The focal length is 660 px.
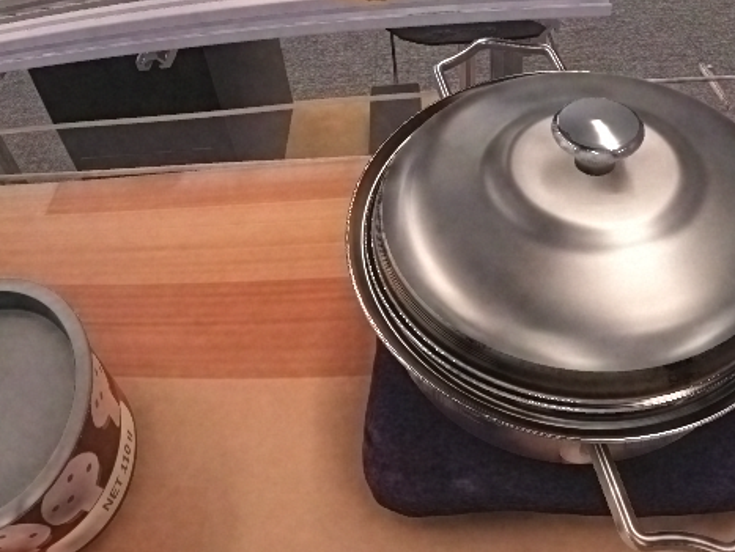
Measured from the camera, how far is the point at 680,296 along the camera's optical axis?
9.7 cm

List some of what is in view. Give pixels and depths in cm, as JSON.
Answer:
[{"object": "silver pot lid", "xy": [561, 294], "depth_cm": 10.1}]

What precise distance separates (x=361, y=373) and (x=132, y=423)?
58mm

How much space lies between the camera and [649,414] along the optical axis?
101 mm

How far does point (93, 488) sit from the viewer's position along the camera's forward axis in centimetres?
13.0

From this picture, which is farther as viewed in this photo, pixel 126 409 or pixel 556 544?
pixel 126 409

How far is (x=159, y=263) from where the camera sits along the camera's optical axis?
0.613ft

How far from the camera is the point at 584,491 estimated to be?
122 millimetres

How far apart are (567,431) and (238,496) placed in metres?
0.078

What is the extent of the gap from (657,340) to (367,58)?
43.63 inches

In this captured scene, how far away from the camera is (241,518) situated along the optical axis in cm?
13.9

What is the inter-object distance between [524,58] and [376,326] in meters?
1.071

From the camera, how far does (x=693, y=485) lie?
4.65 inches

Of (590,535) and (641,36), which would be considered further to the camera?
(641,36)

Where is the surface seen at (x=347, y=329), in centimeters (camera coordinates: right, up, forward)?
(-0.5, -1.4, 16.6)

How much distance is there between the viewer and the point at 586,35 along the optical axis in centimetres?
110.4

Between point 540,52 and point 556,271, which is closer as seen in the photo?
point 556,271

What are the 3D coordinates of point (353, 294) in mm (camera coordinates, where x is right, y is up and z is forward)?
(-4, -5, 173)
